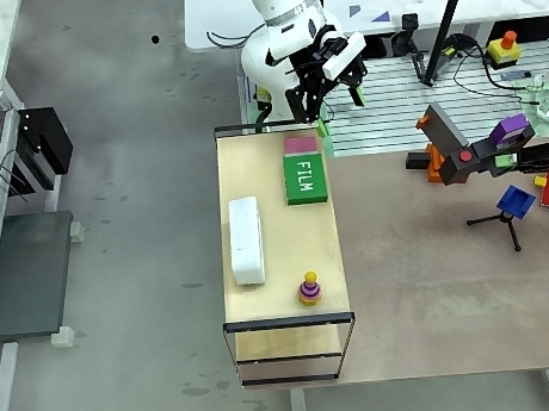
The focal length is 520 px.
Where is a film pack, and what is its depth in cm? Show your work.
Location: (298, 190)
Edge pixels: (285, 182), (324, 177)
Size in the image = sqrt((324 - 285)**2 + (182 - 177)**2) = 39 px
True size ~ 6.9 cm
Depth = focal length * true size / size in the image = 520 * 6.9 / 39 = 92.0 cm
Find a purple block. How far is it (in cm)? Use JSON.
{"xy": [501, 135], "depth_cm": 96.5}
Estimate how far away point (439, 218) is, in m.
1.278
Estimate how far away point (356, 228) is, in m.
1.284
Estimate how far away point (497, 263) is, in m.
1.212
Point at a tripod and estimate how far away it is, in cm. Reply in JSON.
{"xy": [514, 200], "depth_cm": 115.9}
